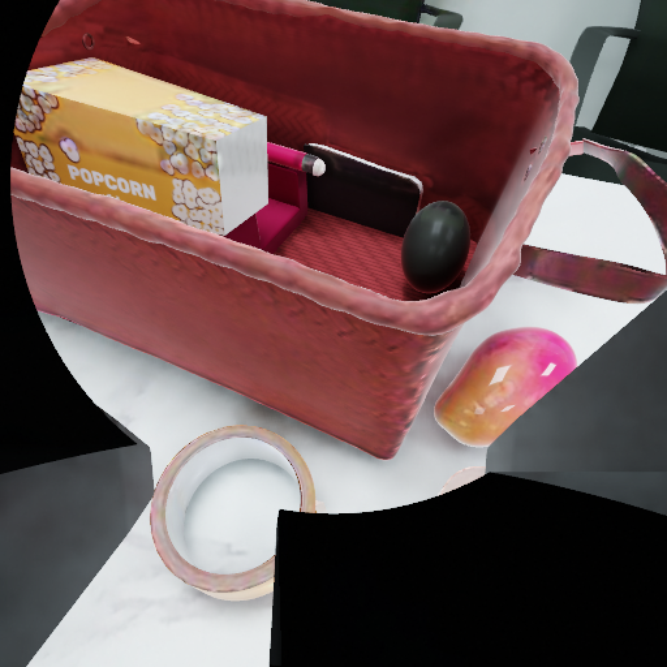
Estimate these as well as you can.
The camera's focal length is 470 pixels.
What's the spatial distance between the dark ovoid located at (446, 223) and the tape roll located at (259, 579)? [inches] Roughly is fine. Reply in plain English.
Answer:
approx 10 inches
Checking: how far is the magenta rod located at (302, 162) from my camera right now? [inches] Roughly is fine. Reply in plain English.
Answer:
16 inches or so.
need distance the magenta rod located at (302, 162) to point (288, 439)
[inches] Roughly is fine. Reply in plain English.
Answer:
Just about 9 inches.
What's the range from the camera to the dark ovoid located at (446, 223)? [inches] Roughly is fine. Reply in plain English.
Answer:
It's about 14 inches away.
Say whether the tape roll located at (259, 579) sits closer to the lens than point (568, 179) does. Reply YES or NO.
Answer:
YES
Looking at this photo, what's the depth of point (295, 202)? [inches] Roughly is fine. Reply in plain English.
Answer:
I'd estimate 17 inches.
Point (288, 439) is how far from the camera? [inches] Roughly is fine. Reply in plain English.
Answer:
It's 13 inches away.
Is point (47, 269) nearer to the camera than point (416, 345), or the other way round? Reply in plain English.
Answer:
Pretty sure it's point (416, 345).
